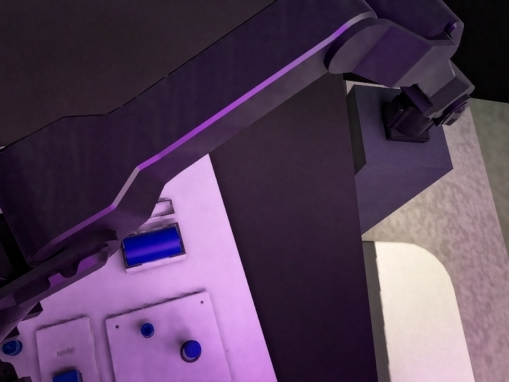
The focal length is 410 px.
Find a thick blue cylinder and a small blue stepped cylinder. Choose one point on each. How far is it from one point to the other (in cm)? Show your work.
Thick blue cylinder: pixel (159, 249), depth ≈ 43.9 cm
Small blue stepped cylinder: pixel (17, 345), depth ≈ 39.2 cm
Offset across the image ≈ 15.3 cm
Depth offset = 43.9 - 39.2 = 4.7 cm
Total distance = sqrt(offset across the image^2 + depth offset^2) = sqrt(15.3^2 + 4.7^2) = 16.0 cm
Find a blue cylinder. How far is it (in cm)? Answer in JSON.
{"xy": [193, 345], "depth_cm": 38.9}
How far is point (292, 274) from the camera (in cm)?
49.4
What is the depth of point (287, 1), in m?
0.217
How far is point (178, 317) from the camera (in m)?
0.435
